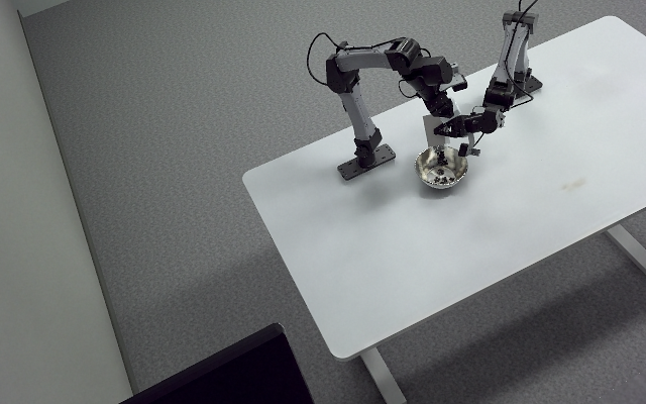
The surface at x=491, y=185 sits 6.4 feet from the camera.
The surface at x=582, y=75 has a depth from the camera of 7.2 feet.
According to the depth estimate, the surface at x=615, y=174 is 6.3 feet from the camera.
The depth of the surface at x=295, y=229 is 6.4 feet.
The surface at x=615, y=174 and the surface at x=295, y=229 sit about 3.4 feet from each other.
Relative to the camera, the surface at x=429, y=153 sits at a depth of 6.6 feet.
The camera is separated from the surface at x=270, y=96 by 11.6 feet.
